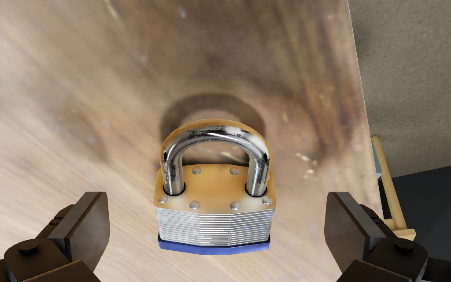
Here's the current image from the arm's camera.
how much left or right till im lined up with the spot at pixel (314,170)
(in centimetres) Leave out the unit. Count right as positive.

4.3

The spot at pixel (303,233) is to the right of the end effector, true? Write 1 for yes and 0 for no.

1

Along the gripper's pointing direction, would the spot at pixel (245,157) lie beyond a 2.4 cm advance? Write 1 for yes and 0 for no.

0

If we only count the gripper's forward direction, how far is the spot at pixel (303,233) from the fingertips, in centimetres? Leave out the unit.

5.4

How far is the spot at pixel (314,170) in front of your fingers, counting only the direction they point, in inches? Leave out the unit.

0.7

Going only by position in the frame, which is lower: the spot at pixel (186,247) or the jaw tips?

the spot at pixel (186,247)

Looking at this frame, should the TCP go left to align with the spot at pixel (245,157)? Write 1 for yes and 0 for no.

0

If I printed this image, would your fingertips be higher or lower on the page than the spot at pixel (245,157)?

lower

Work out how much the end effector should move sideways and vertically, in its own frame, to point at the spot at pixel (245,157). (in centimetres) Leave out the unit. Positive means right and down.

1.2, -1.7

